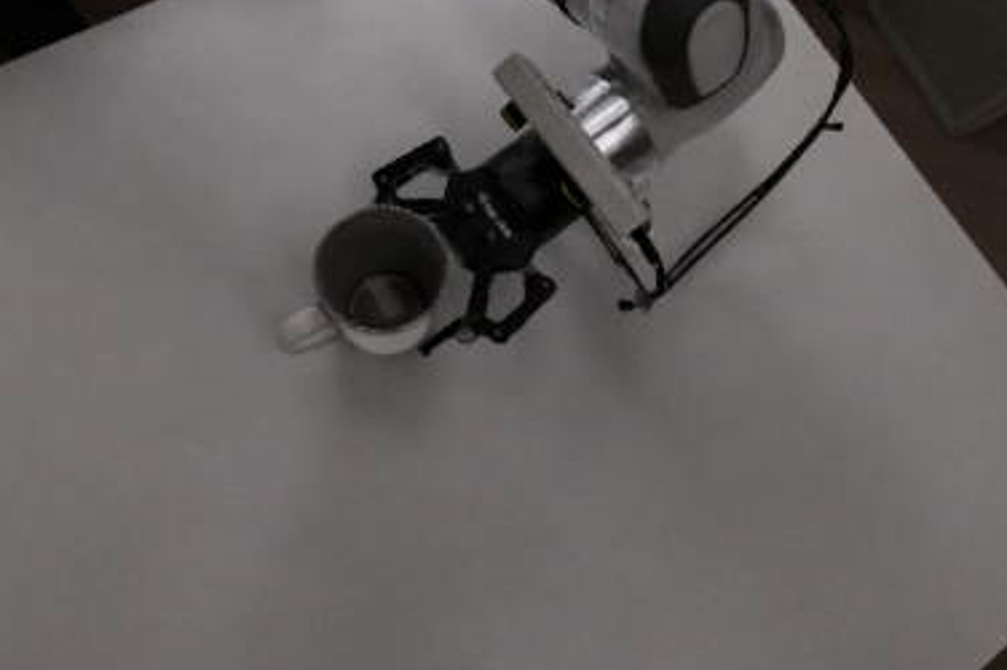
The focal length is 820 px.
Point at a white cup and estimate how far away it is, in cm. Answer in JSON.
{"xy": [360, 298], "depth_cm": 61.9}
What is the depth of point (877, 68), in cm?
168.0
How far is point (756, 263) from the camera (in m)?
0.695
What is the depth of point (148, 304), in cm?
60.6
